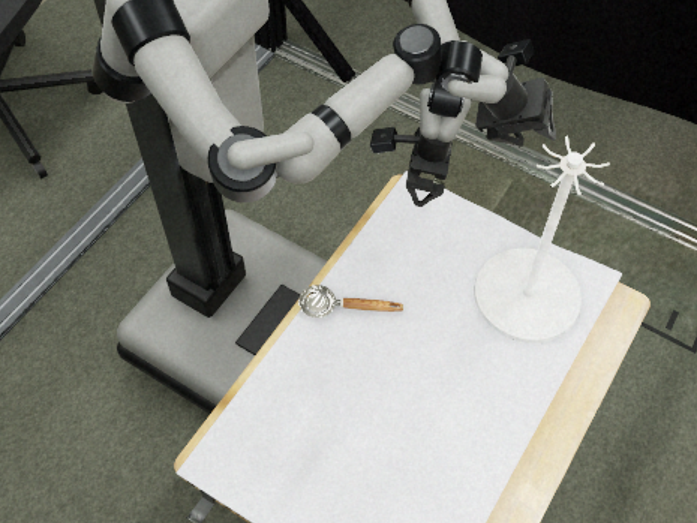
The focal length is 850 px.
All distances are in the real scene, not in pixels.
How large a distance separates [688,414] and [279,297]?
110.0 cm

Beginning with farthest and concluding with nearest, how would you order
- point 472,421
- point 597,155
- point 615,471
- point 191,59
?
point 597,155 > point 615,471 > point 472,421 > point 191,59

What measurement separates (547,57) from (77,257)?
1.609 metres

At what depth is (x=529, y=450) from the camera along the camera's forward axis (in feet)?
5.089

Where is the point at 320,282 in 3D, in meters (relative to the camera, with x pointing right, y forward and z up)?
(-0.058, 1.736, -0.043)

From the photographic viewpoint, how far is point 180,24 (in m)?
1.117

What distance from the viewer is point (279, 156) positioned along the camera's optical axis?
107.4 cm

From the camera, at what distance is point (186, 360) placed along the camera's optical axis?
2060 mm

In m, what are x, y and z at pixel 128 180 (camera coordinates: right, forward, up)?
(-0.665, 2.575, 0.244)

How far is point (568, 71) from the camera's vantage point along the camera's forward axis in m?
2.793

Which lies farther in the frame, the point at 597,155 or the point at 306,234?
the point at 597,155

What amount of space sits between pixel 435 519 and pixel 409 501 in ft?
0.172

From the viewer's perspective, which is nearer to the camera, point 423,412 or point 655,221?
point 423,412

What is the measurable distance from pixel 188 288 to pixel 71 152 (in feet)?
2.812

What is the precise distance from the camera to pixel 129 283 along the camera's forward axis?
7.885 feet

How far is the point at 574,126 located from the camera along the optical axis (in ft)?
8.975

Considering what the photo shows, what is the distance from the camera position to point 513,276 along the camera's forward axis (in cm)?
171.3
